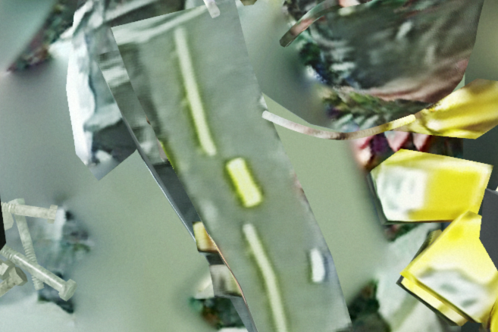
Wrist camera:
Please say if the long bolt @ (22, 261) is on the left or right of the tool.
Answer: Compared with the jaws, the long bolt @ (22, 261) is off to the left.
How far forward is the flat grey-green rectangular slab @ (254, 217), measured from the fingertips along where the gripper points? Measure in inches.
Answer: Along the gripper's pointing direction, the flat grey-green rectangular slab @ (254, 217) lies ahead of the fingertips by 4.1 in.
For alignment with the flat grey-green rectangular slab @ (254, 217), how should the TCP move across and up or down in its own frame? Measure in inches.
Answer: The in-plane displacement from the gripper axis to the flat grey-green rectangular slab @ (254, 217) amounts to 0.1 in to the right and 1.9 in down.
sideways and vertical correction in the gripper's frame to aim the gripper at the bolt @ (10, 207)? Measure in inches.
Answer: The in-plane displacement from the gripper axis to the bolt @ (10, 207) amounts to 4.8 in to the left and 3.2 in down.
